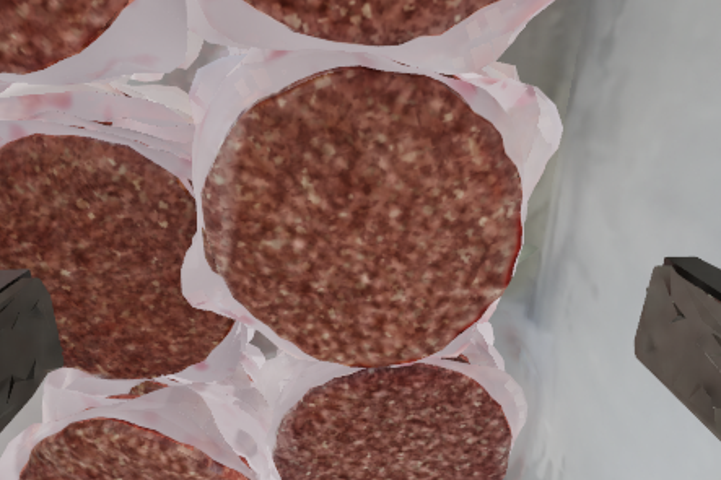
What's the distance from the claw tips to pixel <559, 394>? 203 mm
how much further forward from fingertips to pixel <415, 106> 103 mm
left or right of the jaws: pixel <632, 295> right
Pixel <632, 295>: still ahead of the fingertips after they advance 200 mm in the direction they face? (yes/no) no
Relative to my gripper, is pixel <415, 106> on the left or the right? right
